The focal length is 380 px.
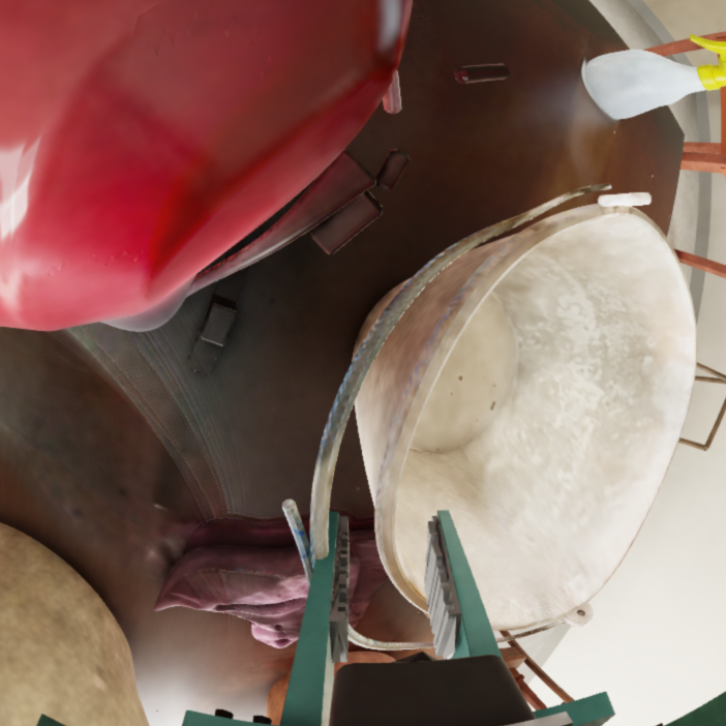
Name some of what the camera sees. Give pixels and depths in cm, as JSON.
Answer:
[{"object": "white spray bottle", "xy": [627, 93], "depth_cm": 29.1}, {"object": "weathered grey-beige bucket", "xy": [553, 476], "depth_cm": 27.3}]

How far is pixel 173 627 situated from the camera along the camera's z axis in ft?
0.909

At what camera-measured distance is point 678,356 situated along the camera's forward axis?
0.688ft

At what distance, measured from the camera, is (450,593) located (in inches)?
3.40

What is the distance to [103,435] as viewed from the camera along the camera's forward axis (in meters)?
0.234

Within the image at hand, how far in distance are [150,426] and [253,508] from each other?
0.107 metres

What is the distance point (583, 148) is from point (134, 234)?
0.457m

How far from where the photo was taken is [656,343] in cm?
22.2

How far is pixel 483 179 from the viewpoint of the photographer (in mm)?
302

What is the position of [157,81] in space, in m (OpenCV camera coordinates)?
(-0.031, -0.044, 0.042)

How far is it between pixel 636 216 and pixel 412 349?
14.1cm

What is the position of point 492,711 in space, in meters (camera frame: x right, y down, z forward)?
(0.014, 0.037, 0.027)

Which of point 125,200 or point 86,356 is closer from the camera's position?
point 125,200

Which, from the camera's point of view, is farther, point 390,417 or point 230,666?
point 230,666

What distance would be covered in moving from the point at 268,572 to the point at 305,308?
0.204 meters

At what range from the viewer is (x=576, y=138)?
0.332 metres

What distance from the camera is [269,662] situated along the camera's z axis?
1.062ft

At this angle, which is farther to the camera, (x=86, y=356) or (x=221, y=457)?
(x=221, y=457)
